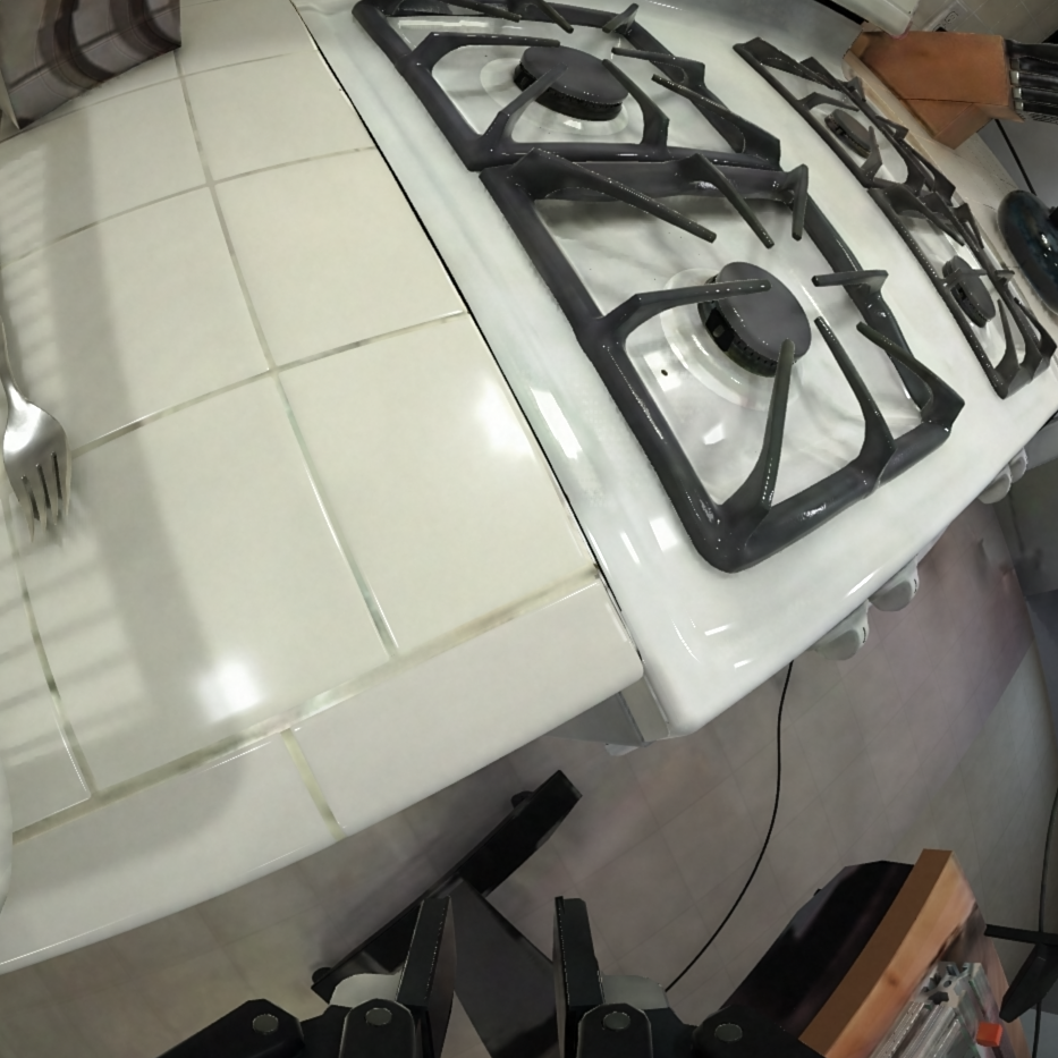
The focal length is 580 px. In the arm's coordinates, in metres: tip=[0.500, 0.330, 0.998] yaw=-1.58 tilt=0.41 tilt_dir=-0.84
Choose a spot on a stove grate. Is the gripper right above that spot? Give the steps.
Stove grate: pixel (748, 513)
Going straight down, the gripper lands at: (354, 722)
Error right in the image ≈ 0.109 m
Error up in the image ≈ 0.126 m
Image right, in the arm's axes = (cos(yaw), sin(yaw)) = (cos(-1.58), sin(-1.58)) = (-0.009, -1.000)
Image up, in the arm's axes = (-sin(yaw), cos(yaw)) = (1.000, -0.009)
Move = error right * image right + error up * image up = 0.109 * (-0.009, -1.000) + 0.126 * (1.000, -0.009) = (0.125, -0.110) m
New position = tip + move = (0.500, 0.330) + (0.125, -0.110) = (0.625, 0.220) m
Length of the move = sqrt(0.125^2 + (-0.110)^2) = 0.167 m
Lined up (within 0.02 m)? 0.167 >= 0.02, so no
